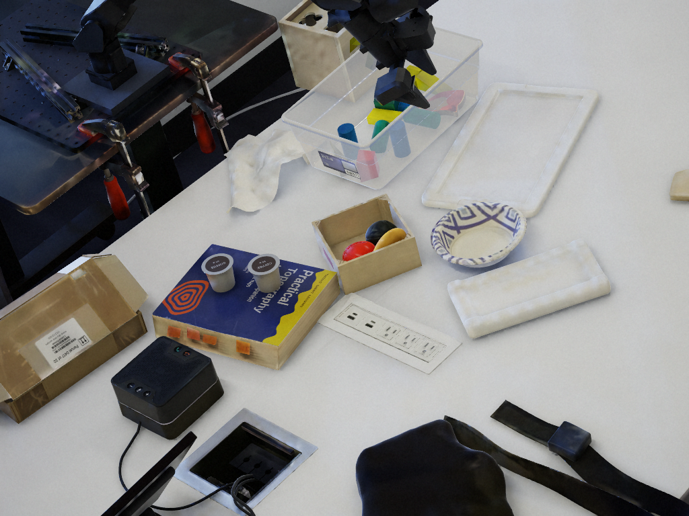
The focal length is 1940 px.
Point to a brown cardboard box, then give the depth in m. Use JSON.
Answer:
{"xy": [94, 299], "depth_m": 3.067}

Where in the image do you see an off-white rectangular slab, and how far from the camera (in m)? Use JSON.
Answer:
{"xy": [500, 144], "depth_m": 3.276}

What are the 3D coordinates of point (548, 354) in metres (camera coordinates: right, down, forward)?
(0.301, 0.143, 2.869)

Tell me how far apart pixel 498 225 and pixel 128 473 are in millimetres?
716

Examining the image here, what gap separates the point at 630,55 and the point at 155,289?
0.932 m

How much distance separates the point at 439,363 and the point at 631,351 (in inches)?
11.23

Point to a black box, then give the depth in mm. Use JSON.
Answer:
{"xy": [173, 396], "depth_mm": 2872}

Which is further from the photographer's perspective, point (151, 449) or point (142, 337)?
point (142, 337)

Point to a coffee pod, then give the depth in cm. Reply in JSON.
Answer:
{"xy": [221, 269], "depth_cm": 304.1}

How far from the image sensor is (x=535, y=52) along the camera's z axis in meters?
3.469

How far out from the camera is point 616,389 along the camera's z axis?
2.783 meters

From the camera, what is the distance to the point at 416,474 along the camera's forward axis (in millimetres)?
2666

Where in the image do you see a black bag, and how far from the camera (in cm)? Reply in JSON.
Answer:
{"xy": [418, 465], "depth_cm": 267.9}

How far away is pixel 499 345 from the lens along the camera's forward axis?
9.536ft

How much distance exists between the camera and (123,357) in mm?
3075

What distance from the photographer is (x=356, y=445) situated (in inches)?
110.72

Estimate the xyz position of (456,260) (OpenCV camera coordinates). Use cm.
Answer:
(17.4, 0.4, 302.0)

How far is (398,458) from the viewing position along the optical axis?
2701 mm

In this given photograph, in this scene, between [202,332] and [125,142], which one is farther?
[125,142]

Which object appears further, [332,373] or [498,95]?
[498,95]

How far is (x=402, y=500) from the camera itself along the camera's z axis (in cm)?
263.8

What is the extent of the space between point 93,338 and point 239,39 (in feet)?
2.218
